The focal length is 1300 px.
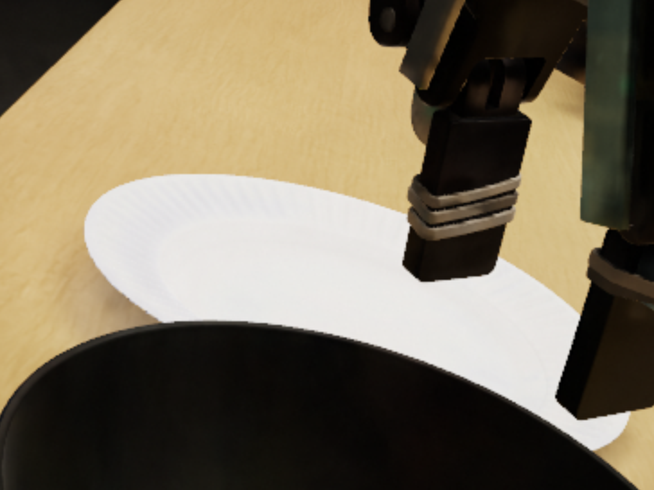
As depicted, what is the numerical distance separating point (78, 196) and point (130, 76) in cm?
19.7

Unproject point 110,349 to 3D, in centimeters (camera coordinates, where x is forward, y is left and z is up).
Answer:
(32.7, 5.5, -2.6)

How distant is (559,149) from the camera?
895mm

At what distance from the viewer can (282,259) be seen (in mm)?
577

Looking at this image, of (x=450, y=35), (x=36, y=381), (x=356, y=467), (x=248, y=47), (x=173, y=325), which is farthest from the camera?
(x=248, y=47)

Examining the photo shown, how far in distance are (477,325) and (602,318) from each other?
340 mm

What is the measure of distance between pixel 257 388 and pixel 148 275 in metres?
0.140

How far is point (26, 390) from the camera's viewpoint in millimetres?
292

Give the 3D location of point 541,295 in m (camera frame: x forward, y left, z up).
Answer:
(0.595, -0.097, -0.023)

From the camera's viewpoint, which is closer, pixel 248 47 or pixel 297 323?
pixel 297 323

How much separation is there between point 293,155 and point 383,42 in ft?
1.420

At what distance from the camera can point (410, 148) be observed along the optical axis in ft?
2.607

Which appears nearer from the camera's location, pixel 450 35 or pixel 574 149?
pixel 450 35

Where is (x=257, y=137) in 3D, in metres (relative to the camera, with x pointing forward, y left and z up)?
(0.726, 0.038, 0.059)

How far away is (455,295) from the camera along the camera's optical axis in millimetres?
592

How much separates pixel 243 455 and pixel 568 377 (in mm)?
142

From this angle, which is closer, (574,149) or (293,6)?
(574,149)

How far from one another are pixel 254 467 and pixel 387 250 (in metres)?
0.252

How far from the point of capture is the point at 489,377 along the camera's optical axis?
53.0 centimetres

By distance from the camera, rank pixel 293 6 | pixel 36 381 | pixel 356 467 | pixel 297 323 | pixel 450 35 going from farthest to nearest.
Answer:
pixel 293 6 > pixel 297 323 > pixel 356 467 > pixel 36 381 > pixel 450 35

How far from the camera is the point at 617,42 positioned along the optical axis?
215mm

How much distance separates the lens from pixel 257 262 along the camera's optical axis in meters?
0.565

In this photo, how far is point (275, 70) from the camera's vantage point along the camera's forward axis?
2.825 ft
